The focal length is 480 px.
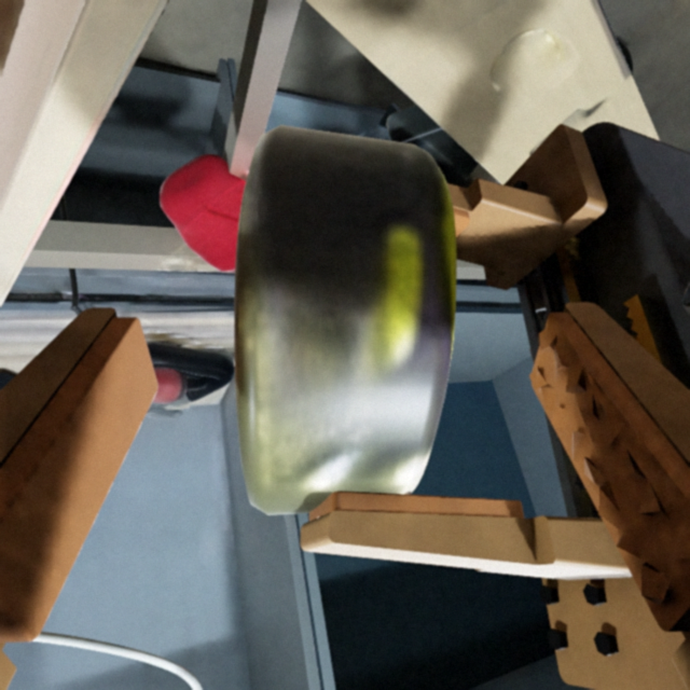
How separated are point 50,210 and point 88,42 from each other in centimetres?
8.3

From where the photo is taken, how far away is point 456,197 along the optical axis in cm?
11.2

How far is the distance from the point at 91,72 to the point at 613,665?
0.657 ft

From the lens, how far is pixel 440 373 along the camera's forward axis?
6.3 centimetres

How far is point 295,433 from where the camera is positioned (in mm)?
62

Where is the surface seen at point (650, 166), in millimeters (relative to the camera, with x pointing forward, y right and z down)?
(121, 77, -45)

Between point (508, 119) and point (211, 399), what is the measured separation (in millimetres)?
920

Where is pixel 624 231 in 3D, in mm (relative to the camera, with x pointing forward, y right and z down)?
(116, 67, -27)

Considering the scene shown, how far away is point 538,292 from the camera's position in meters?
0.135

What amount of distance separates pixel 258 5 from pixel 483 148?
0.319 metres

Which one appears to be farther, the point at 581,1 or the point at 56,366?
the point at 581,1

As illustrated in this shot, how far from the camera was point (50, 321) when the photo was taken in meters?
0.821

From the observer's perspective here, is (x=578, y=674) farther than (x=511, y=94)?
No

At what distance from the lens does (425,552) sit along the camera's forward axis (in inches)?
2.81

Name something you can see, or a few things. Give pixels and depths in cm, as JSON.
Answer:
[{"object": "short round cylinder", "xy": [320, 410], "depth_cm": 6.1}]

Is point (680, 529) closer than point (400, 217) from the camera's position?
Yes

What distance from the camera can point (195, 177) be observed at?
1.950 feet

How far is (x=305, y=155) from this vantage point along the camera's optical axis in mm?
65
